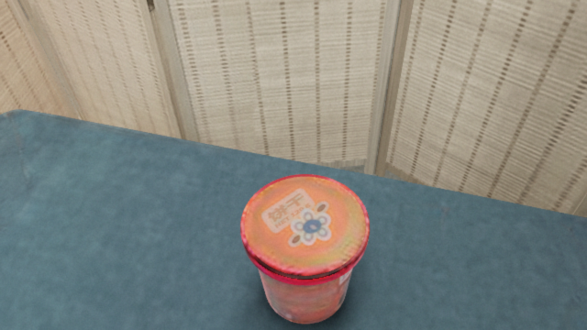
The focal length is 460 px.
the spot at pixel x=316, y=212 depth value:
0.419m.
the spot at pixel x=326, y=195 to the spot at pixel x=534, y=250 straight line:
0.263m.
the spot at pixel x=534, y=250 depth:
0.517m.
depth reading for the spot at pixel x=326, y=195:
0.432m.
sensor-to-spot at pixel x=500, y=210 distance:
0.556m.
